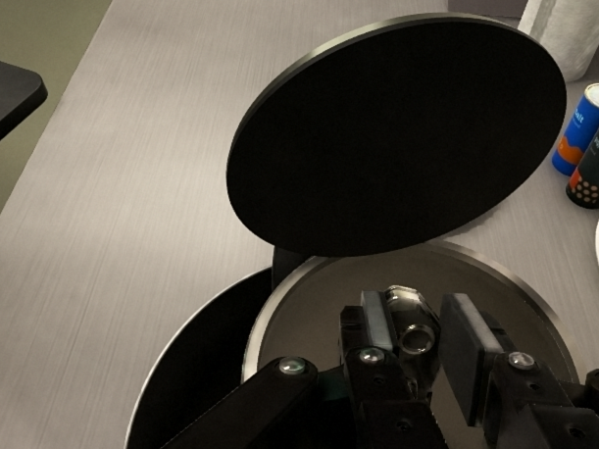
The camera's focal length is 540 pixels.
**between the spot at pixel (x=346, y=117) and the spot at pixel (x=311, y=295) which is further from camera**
I'd go with the spot at pixel (x=311, y=295).

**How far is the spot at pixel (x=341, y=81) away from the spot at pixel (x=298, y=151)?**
About 2.6 cm.

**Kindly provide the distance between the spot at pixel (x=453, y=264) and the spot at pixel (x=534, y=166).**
It's about 5.2 cm.

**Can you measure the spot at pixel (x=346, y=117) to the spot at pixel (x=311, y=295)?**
roughly 10.4 cm

